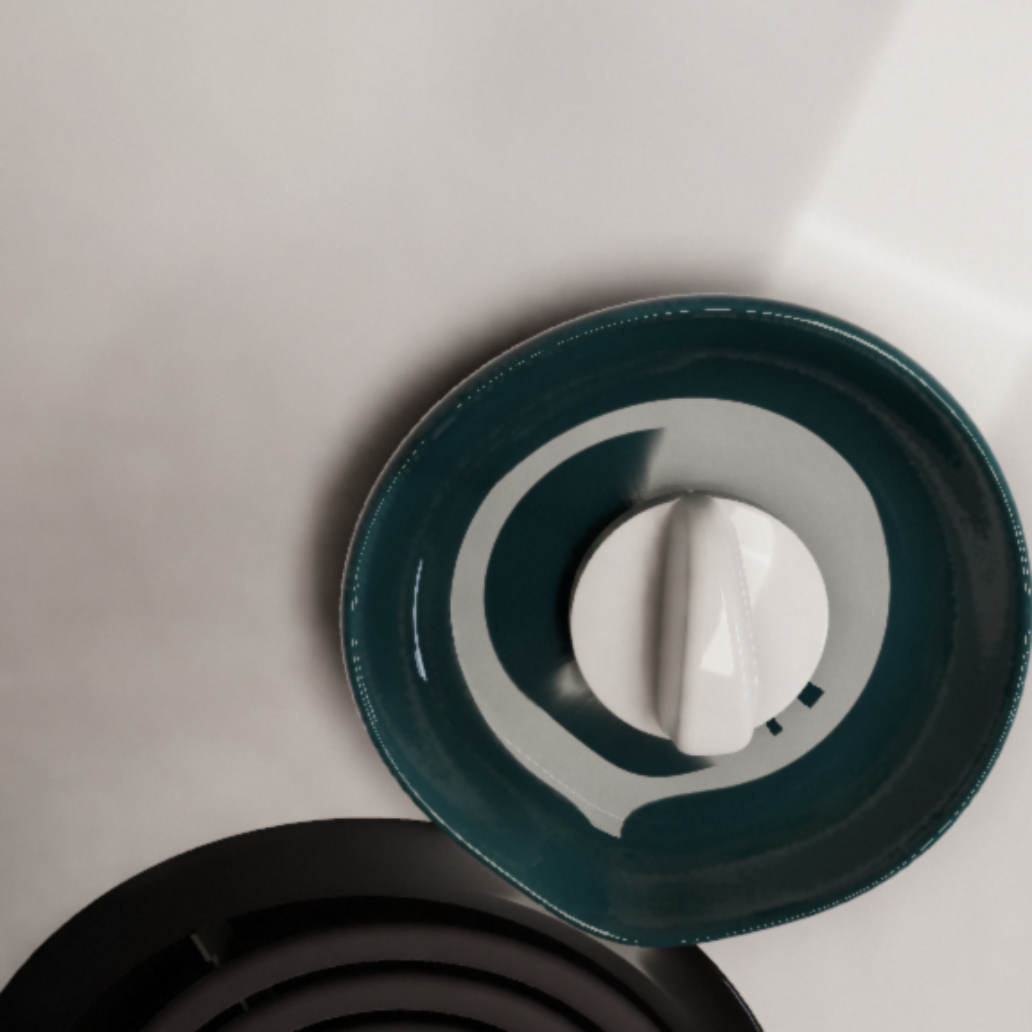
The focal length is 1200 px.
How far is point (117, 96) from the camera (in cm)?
22.4
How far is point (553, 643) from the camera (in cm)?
24.1
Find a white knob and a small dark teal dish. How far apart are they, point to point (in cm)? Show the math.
White knob: at (661, 647), depth ≈ 22.9 cm
Small dark teal dish: at (428, 555), depth ≈ 23.4 cm
Offset across the image ≈ 4.8 cm
Depth offset = 23.4 - 22.9 = 0.5 cm
Distance = √(offset across the image² + depth offset²) = √(4.8² + 0.5²) = 4.8 cm
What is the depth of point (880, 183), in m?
0.228
